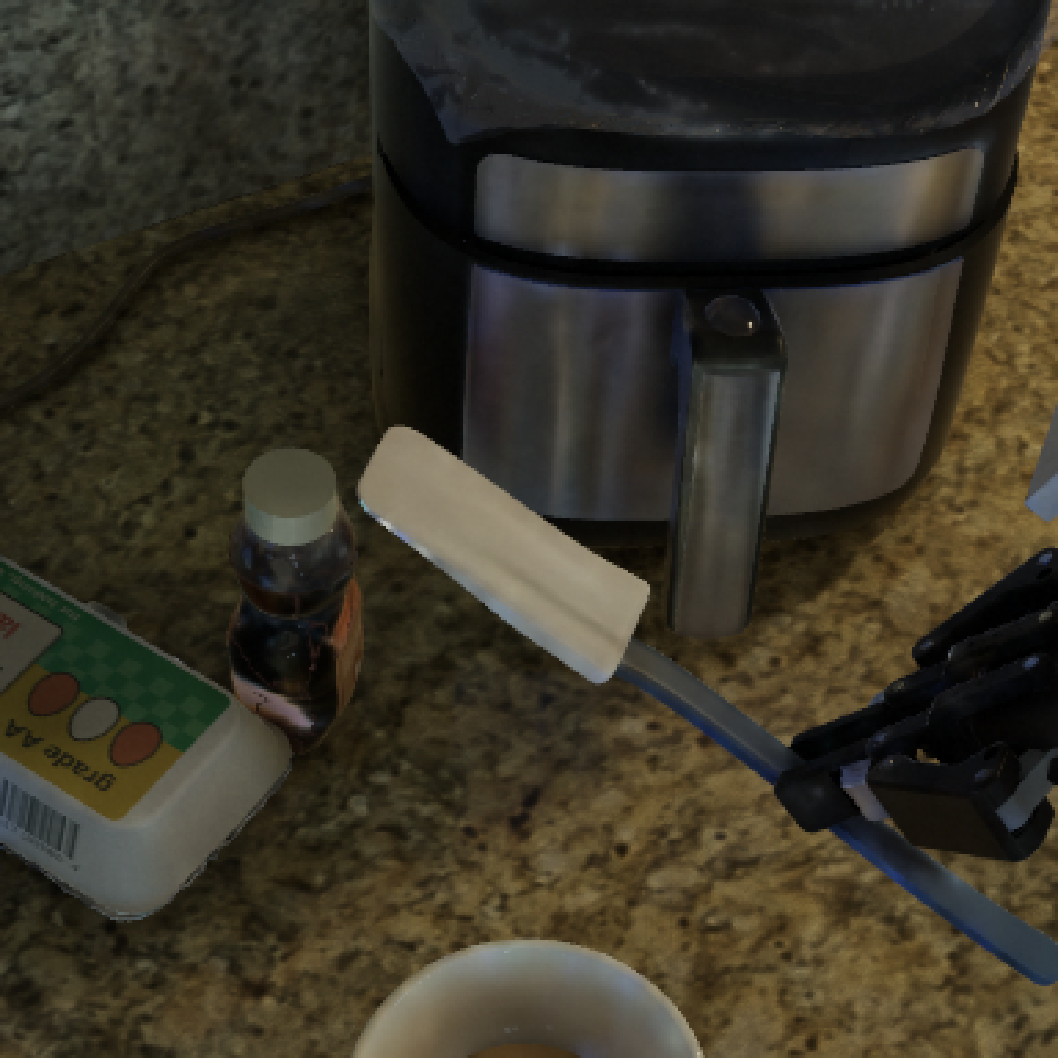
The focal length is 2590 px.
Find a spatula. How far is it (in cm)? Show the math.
Pixel: (494, 535)
Endpoints: (368, 465), (771, 733)
Size in the image = sqrt((771 - 368)**2 + (733 - 465)**2) = 484 px
Actual size ~ 15.5 cm
Distance = focal length * actual size / size in the image = 2590 * 15.5 / 484 = 82.9 cm
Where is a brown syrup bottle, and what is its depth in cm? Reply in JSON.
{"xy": [304, 640], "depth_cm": 102.1}
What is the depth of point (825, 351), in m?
1.04
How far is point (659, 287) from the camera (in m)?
1.00
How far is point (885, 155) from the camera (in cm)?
97.9
